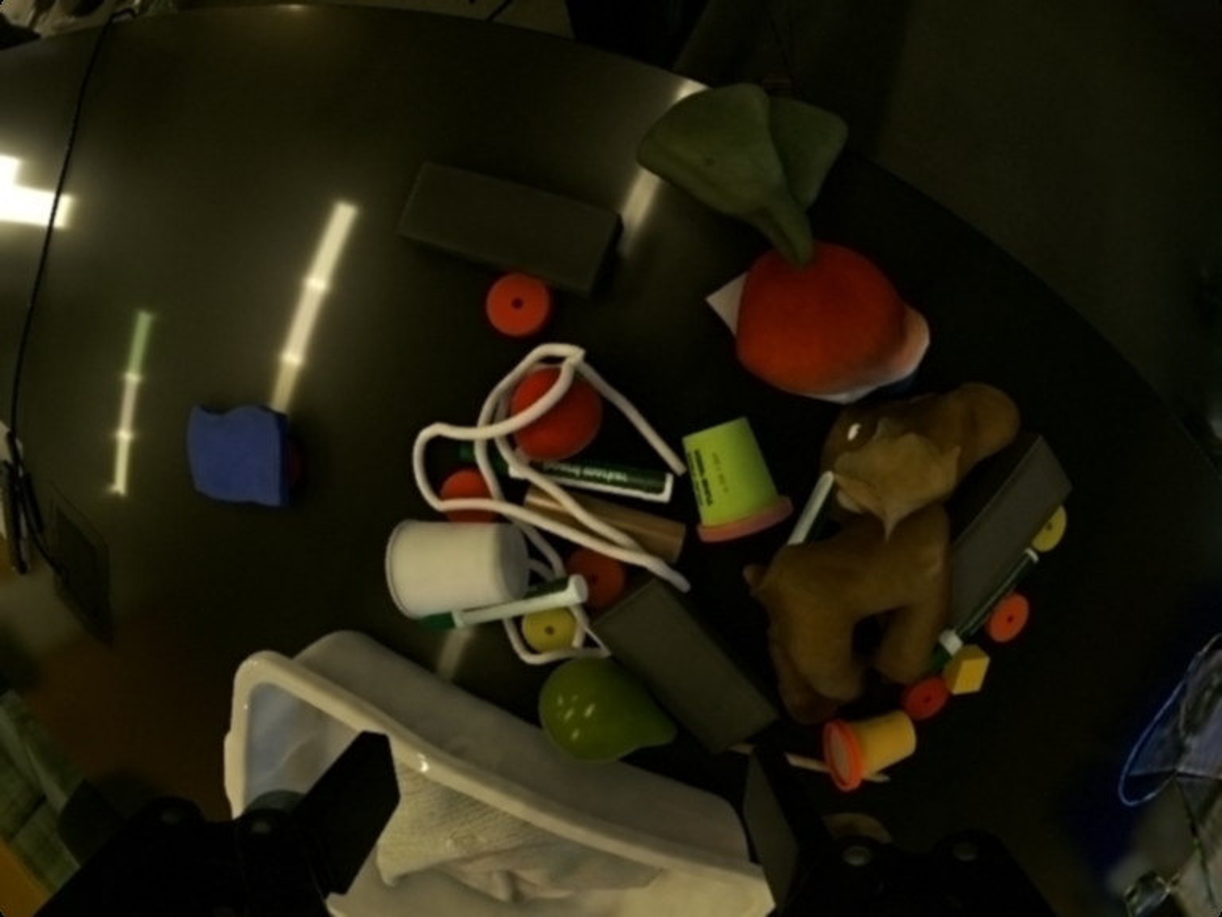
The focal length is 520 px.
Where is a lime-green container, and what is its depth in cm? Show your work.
Position in the image: (718, 460)
Edges: (712, 426), (743, 518)
Apparent span = sqrt((743 - 712)^2 + (518 - 426)^2) = 97 px
Real span: about 4.8 cm
Depth = focal length * real span / apparent span = 520 * 4.8 / 97 = 25.7 cm
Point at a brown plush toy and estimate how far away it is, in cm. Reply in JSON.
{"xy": [899, 515], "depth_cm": 23.0}
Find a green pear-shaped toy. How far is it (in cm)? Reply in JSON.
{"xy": [587, 720], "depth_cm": 26.1}
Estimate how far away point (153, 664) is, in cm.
37.8
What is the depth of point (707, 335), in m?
0.28
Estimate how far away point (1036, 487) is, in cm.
25.2
